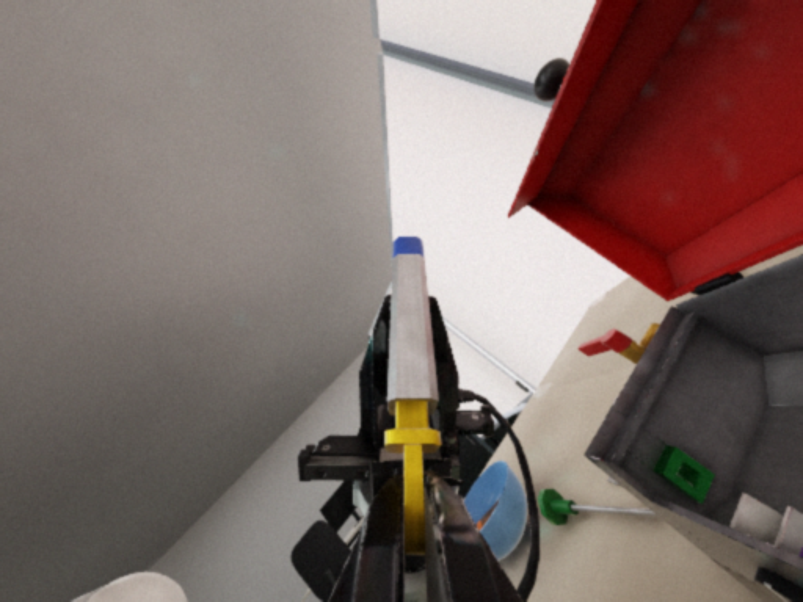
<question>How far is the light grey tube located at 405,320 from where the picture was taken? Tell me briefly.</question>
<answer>Roughly 3.7in.</answer>
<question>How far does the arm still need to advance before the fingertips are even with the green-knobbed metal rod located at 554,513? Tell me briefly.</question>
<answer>6.5in forward.</answer>
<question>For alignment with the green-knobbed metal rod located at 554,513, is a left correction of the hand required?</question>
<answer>Nope</answer>
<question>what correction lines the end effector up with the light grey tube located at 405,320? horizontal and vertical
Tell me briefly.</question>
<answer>0.1in to the left and 1.8in up, then it's aligned.</answer>
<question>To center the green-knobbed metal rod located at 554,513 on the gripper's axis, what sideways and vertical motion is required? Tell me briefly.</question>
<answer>Move the gripper 6.8in to the right and 8.5in down.</answer>
